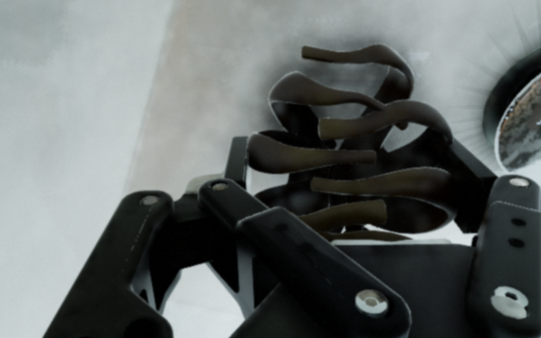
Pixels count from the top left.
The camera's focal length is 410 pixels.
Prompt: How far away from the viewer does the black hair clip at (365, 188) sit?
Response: Approximately 13.4 cm.

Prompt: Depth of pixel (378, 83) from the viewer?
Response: 16.7 cm.

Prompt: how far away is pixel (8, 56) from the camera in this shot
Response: 9.1 cm, roughly.

